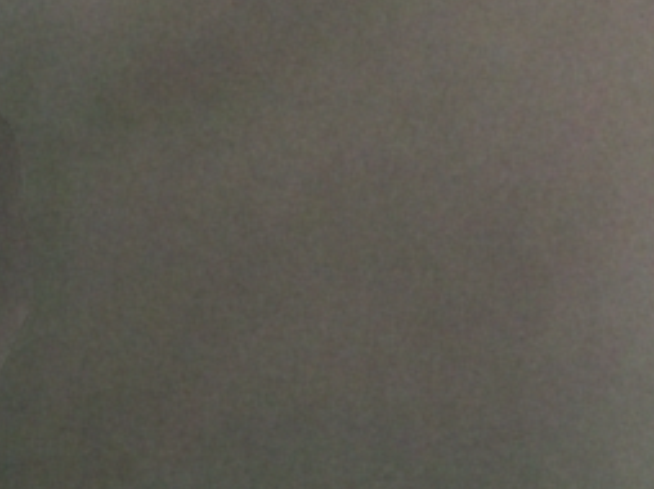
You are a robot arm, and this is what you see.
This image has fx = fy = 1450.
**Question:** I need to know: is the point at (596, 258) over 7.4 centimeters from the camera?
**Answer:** yes

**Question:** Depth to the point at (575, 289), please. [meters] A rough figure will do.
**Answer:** 0.15 meters, roughly.

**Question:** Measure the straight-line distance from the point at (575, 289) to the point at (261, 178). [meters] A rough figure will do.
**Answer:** Best guess: 0.04 meters.

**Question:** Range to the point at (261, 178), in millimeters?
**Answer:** About 167 millimeters from the camera.

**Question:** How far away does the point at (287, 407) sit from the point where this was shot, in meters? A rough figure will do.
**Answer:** It's 0.17 meters away.

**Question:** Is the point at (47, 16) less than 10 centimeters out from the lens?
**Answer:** no

